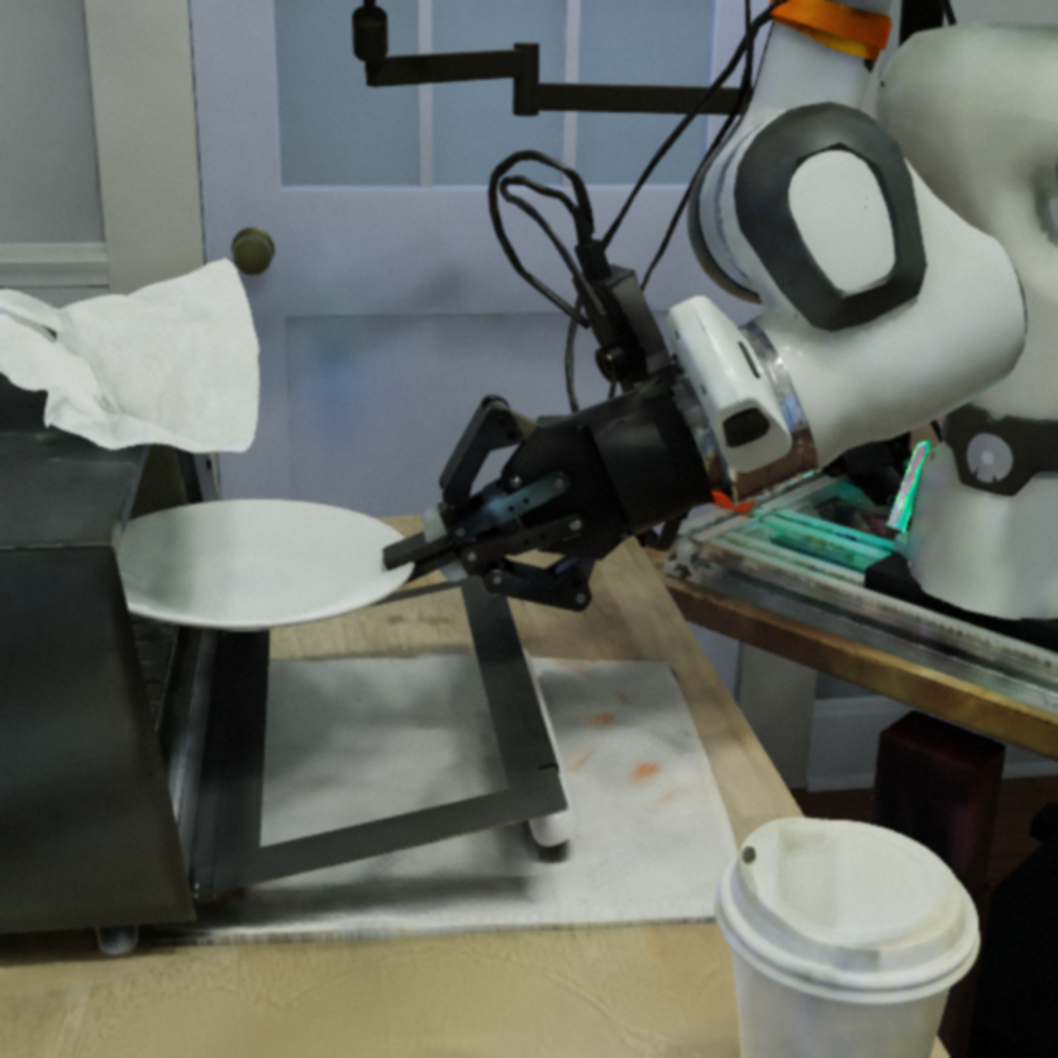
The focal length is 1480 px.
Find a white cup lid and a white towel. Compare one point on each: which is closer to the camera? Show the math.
White cup lid: pixel (815, 938), depth ≈ 50.3 cm
White towel: pixel (167, 346), depth ≈ 76.0 cm
Compare the depths: 50.3 < 76.0
Closer to the camera: white cup lid
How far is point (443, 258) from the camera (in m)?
2.09
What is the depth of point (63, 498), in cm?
64.8
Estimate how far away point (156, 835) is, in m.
0.65
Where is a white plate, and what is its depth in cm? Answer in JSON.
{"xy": [263, 559], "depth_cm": 82.0}
